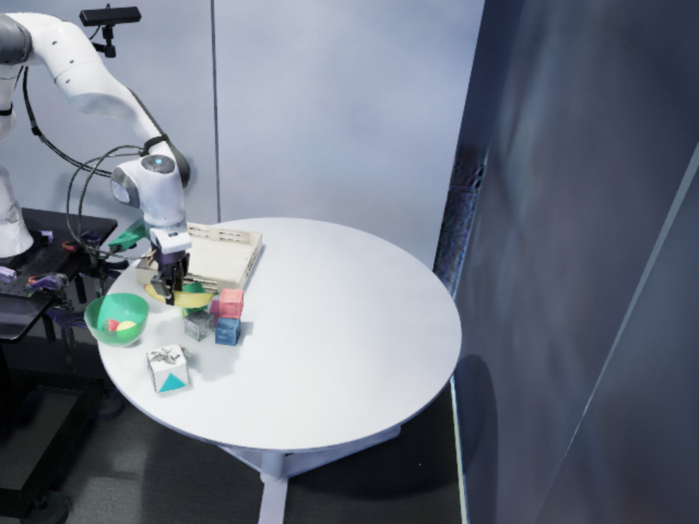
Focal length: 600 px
Find the distance between the green bowl at (x=128, y=310) and the yellow banana at (x=193, y=299).
A. 0.25 meters
B. 0.18 meters
C. 0.12 meters
A
From the camera, how far is the green bowl at (x=128, y=310)?
A. 1.06 meters
B. 1.56 meters
B
Is the point at (x=214, y=217) at a shallower depth than the blue cube at (x=232, y=334)?
A. No
B. Yes
A
Estimate depth: the yellow banana at (x=193, y=299).
A. 0.63 meters
B. 1.42 meters
C. 0.94 meters
D. 2.13 meters
B
Depth check: is the grey cube at (x=192, y=325) in front of the point at (x=46, y=63) from the camera's point of view?
A. No
B. Yes
A
Tell me how far into the scene the point at (x=575, y=167) sits, measured from the camera.
A. 1.37 meters
B. 0.73 meters
A
